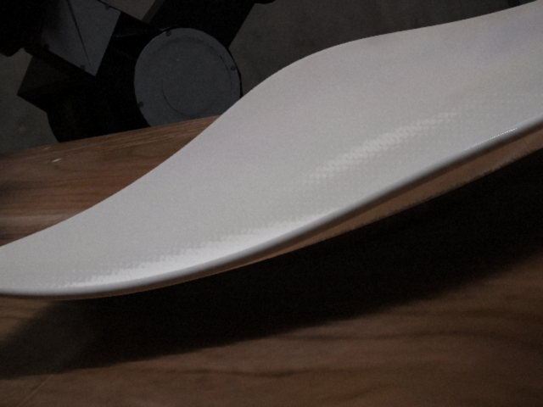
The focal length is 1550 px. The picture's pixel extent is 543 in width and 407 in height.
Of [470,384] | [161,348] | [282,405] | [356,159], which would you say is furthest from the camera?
[356,159]

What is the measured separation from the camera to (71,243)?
44.2cm

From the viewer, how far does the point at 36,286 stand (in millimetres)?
383

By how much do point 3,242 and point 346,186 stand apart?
0.776 feet

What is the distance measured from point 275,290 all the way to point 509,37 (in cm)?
16.3

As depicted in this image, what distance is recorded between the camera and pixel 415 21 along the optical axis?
1688mm

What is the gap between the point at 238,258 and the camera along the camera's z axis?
332 millimetres

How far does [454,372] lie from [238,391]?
0.056 metres

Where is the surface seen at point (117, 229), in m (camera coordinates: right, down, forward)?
(-0.045, 0.008, 0.452)

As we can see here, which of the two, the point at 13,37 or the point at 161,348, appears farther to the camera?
the point at 13,37

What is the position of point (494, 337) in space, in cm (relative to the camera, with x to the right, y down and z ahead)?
(4.0, 2.4, 27.5)

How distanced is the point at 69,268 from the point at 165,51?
55.6cm

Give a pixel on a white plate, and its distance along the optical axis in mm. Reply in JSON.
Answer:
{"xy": [444, 90], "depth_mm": 483}

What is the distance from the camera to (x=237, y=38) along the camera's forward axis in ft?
5.183

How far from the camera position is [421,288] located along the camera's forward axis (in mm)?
322

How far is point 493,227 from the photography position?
0.343 meters

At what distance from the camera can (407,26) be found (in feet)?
5.520

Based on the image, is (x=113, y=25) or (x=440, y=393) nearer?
(x=440, y=393)
